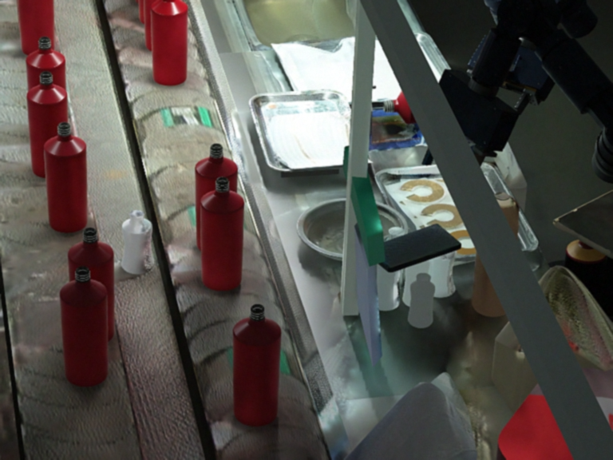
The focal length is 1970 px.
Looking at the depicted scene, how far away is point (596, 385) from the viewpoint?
314.4cm

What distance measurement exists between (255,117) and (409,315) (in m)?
0.700

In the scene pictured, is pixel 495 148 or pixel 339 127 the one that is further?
pixel 339 127

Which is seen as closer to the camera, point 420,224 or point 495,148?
point 495,148

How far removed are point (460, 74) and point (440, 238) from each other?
307 mm

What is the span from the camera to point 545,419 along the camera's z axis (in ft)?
10.094

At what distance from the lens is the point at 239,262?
352.4cm

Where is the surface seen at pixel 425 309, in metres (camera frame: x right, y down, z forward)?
(0.210, 0.140, 3.463)

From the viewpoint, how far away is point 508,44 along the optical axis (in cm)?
329.2

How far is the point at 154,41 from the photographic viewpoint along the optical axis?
4.124 meters

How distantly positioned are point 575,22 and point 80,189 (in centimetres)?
101.0

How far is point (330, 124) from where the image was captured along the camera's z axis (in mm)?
4004

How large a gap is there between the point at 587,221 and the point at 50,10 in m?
1.291

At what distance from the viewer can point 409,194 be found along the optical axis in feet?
12.636

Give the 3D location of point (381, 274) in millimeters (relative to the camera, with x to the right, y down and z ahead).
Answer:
(132, 78, 3484)

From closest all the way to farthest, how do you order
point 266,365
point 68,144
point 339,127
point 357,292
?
point 266,365
point 357,292
point 68,144
point 339,127

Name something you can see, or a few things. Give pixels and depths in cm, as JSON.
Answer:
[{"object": "bottle", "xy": [228, 208], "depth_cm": 344.8}, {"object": "white sheet", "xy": [302, 136], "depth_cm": 395.7}, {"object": "metal tray", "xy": [299, 105], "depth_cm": 407.0}]

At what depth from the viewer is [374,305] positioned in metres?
3.288
